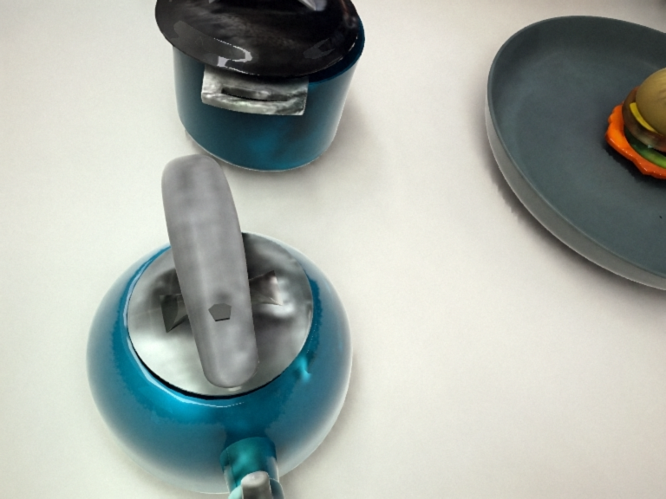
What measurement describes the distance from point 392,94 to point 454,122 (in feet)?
0.17

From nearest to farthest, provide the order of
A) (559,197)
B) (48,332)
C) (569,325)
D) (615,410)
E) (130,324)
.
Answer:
1. (130,324)
2. (48,332)
3. (615,410)
4. (569,325)
5. (559,197)

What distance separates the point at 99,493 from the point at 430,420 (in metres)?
0.16

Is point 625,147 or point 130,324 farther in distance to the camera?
point 625,147

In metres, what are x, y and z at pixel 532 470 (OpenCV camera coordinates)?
(0.103, 0.114, 0.243)

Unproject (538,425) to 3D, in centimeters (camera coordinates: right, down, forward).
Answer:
(11.1, 9.6, 25.5)

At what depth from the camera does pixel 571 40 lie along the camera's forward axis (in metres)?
0.40

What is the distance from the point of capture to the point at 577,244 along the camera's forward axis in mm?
288

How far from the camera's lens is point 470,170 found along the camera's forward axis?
338mm

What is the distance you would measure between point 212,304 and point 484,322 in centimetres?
19.6

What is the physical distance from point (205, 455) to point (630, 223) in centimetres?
31.0

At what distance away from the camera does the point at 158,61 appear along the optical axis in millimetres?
347

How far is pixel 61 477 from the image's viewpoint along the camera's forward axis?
0.696 ft

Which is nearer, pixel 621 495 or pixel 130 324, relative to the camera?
pixel 130 324

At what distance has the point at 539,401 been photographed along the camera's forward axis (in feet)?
0.86

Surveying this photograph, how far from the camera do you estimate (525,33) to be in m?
0.37

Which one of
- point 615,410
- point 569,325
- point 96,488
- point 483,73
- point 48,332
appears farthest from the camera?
point 483,73

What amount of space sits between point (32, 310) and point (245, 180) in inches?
5.51

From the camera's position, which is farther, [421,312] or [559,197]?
[559,197]

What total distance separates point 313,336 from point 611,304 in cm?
21.6

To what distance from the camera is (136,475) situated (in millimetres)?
217

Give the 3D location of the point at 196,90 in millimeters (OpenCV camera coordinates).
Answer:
(-76, -88, 260)

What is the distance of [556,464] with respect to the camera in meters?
0.25
